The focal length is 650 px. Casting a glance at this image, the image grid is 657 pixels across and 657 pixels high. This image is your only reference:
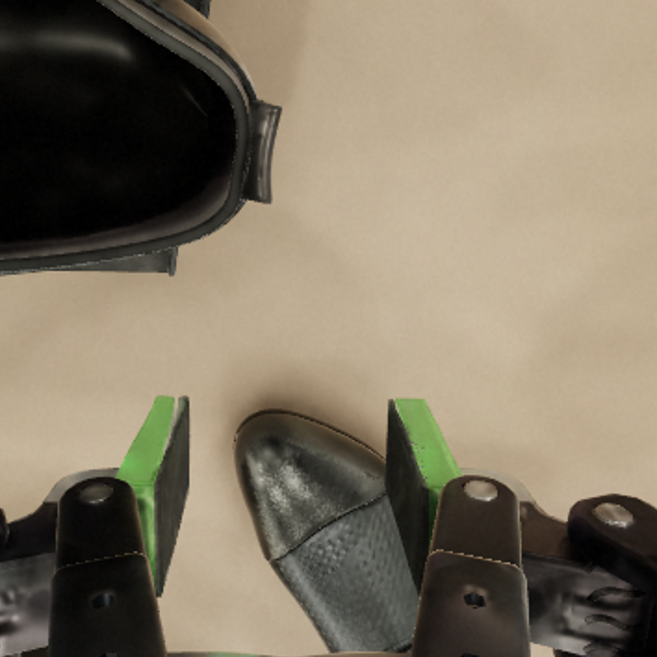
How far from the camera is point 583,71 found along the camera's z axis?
0.324 meters

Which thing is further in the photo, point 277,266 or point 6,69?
point 277,266

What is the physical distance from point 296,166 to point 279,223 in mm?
29

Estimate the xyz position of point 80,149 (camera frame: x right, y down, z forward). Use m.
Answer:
(-0.070, -0.051, 0.178)

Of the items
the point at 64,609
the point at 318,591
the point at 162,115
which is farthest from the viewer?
the point at 318,591

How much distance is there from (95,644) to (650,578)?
70 mm

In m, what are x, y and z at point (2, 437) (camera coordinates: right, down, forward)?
(-0.168, 0.056, 0.324)

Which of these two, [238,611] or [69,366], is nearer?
[69,366]

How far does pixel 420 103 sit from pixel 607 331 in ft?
0.607

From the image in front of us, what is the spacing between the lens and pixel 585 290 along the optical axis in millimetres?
380

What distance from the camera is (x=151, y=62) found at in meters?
0.175

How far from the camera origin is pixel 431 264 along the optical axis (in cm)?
34.7

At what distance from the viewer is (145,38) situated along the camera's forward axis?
0.169 meters

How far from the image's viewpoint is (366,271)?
339mm

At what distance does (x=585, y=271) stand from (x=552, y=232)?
0.115 ft

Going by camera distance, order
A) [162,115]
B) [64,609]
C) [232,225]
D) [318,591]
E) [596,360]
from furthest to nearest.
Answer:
[596,360] > [318,591] > [232,225] > [162,115] > [64,609]

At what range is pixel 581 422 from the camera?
0.423 meters

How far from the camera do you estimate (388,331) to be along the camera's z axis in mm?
358

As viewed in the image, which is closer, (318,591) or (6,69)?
(6,69)

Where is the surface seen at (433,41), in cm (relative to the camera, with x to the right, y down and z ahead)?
(4.7, -13.1, 29.8)

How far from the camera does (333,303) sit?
34.1cm

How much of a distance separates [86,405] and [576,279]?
276 mm

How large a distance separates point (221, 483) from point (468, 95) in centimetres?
24.5
